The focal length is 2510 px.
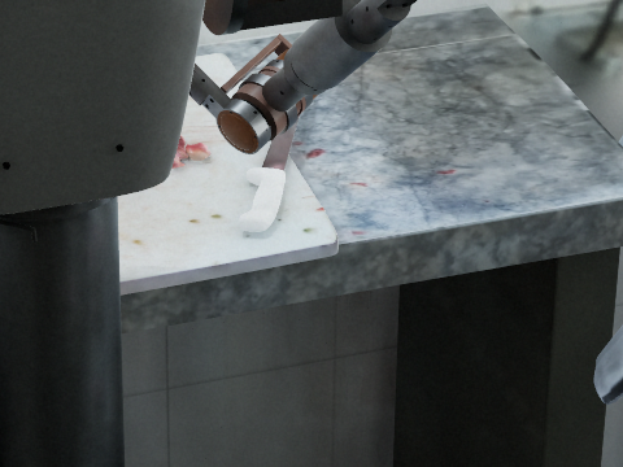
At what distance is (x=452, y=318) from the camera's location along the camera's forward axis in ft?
11.647

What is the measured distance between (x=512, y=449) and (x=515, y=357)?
0.478 ft

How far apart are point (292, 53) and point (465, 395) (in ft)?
3.321

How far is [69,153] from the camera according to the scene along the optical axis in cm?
236.1

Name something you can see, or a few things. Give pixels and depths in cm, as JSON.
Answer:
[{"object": "long knife", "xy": [266, 196], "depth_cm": 294.9}]

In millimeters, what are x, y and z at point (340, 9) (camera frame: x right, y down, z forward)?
(29, -220, 2467)

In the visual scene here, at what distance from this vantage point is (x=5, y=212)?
93.30 inches

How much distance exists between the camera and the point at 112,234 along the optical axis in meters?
2.488

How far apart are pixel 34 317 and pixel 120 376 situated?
0.494 ft

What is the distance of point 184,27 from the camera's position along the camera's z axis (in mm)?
2348

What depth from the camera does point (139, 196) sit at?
3003 millimetres

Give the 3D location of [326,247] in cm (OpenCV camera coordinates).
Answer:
(1.7, 1.6, 289.5)

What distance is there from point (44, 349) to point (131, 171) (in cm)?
22.1

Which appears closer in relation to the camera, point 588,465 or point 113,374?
point 113,374

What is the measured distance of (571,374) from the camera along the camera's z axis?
3258 mm

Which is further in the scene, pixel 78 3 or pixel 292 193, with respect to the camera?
pixel 292 193

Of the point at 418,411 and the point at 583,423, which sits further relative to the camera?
the point at 418,411

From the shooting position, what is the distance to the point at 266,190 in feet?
9.722
